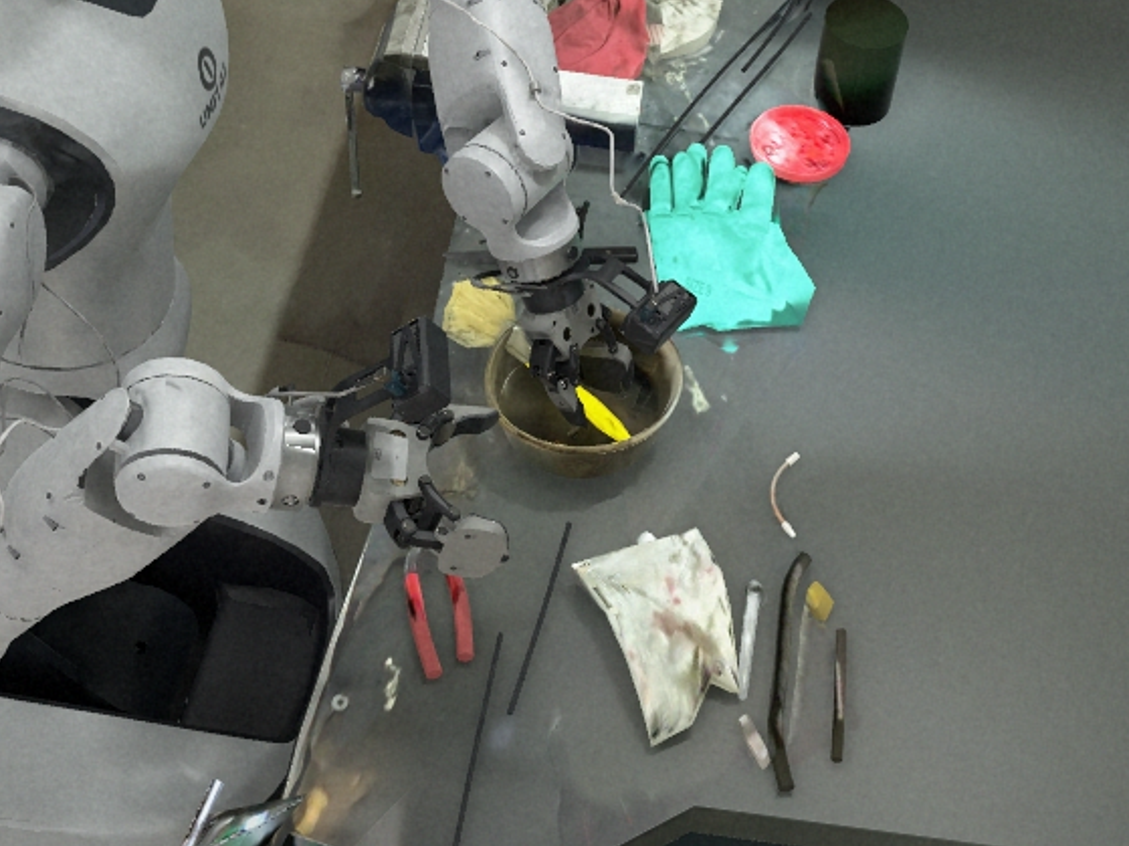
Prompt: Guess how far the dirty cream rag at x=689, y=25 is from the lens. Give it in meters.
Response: 2.12 metres.

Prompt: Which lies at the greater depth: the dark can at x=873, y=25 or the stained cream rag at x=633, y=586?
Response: I think the dark can.

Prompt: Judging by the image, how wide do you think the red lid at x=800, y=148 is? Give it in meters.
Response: Something like 0.11 metres.

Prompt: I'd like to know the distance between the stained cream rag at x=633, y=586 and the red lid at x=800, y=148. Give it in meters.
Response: Around 0.62 metres, point to point.

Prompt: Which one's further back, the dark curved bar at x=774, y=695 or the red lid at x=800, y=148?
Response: The red lid is deeper.

